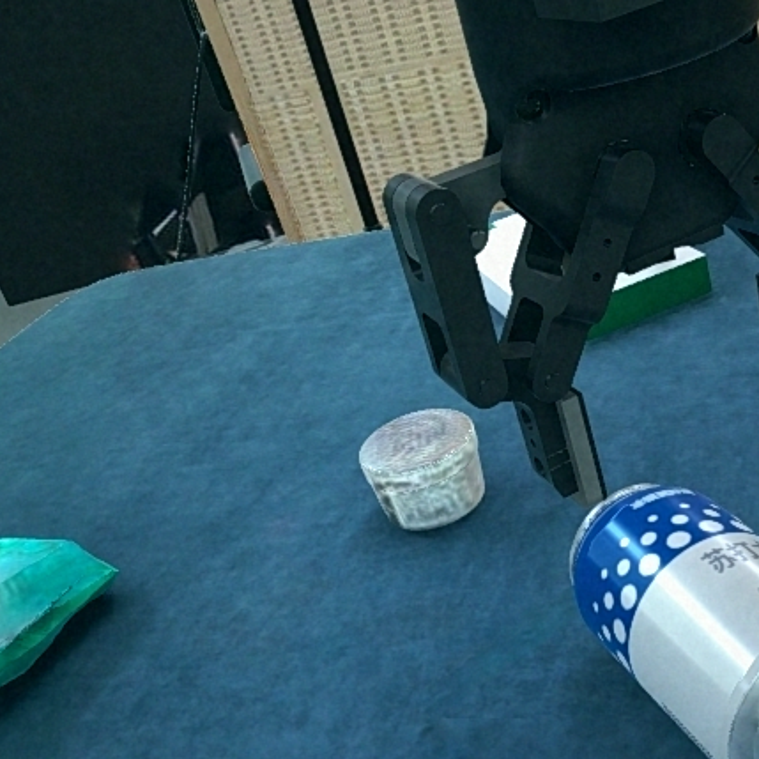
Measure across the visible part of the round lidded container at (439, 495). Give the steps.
True size ≈ 4.9 cm
Endpoints: (385, 514), (482, 481)
Size in the image = √((482 - 385)² + (514 - 481)²) = 102 px
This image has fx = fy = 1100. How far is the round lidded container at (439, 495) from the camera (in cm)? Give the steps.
Depth = focal length · true size / size in the image = 1100 · 4.9 / 102 = 52.8 cm
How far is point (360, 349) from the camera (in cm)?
72.8
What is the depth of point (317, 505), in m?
0.567
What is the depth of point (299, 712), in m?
0.433
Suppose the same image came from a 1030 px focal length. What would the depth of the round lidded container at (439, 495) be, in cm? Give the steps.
Depth = focal length · true size / size in the image = 1030 · 4.9 / 102 = 49.5 cm
